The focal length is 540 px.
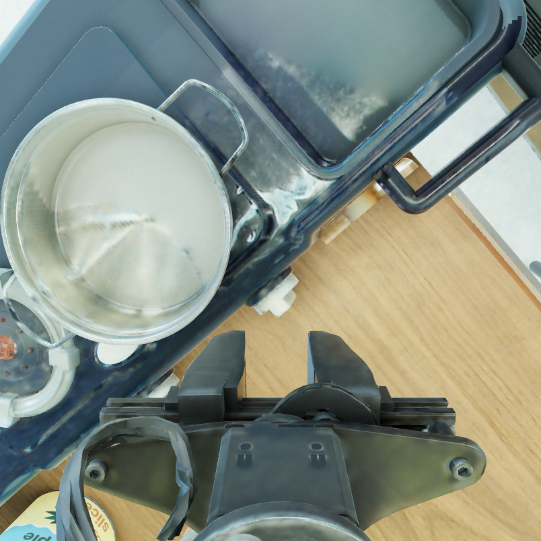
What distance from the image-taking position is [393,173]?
0.777 ft

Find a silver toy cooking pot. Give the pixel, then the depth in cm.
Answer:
(160,207), 24.4 cm

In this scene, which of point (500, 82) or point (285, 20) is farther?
point (500, 82)

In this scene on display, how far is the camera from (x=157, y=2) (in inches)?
9.48

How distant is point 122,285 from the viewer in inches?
9.98

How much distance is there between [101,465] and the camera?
5.13 inches

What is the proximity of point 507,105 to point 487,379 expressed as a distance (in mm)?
559

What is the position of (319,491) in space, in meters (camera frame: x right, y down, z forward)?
(0.010, 0.044, 0.105)

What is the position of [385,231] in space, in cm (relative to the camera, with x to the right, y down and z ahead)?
(6.1, -2.1, 28.4)

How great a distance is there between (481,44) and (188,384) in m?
0.18

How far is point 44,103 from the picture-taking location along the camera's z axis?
0.26 m

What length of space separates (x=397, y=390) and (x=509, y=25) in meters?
0.19

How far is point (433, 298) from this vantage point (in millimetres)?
286

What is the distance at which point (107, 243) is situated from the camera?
25.2cm

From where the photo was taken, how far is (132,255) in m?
0.25

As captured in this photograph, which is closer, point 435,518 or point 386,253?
point 386,253

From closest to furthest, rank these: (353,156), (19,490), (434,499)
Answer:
(353,156)
(434,499)
(19,490)

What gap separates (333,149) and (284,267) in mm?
63
